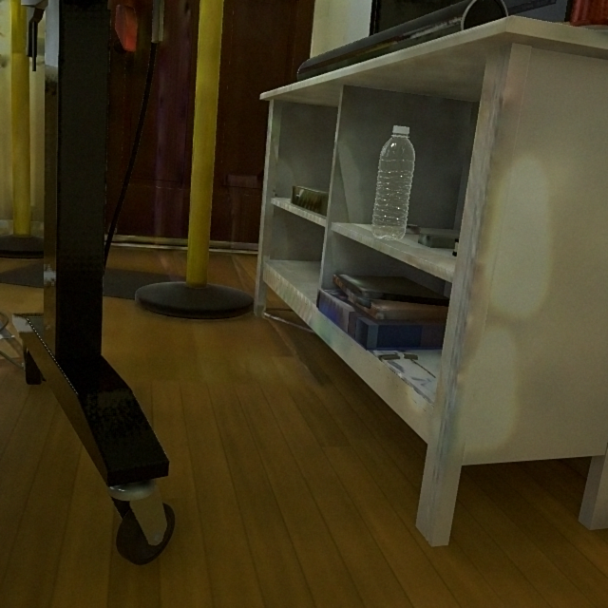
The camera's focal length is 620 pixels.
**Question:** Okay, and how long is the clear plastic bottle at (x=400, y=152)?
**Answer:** 0.18 meters

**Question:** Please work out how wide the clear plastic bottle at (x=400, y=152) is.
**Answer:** 0.06 meters

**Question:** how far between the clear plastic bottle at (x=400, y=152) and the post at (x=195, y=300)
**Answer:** 0.95 meters

